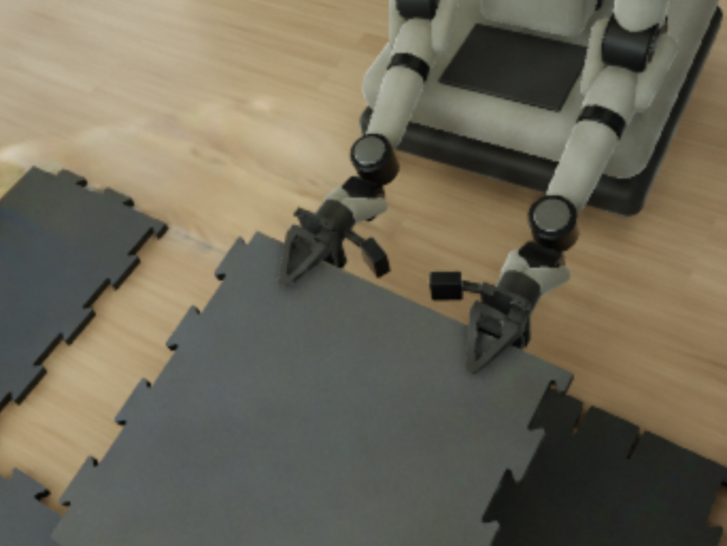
**Question:** The dark rubber tile seen at 43,241 farther than the surface at 555,502 by?
**Answer:** 38 cm

**Question:** i need the depth for the surface at 164,275
**Answer:** 150 cm

**Question:** I'm trying to tell which is farther from the camera, the surface at 224,472 or the surface at 407,211.
**Answer:** the surface at 407,211

**Question:** What distance is the surface at 177,236 from the camera at?
**Answer:** 155 cm

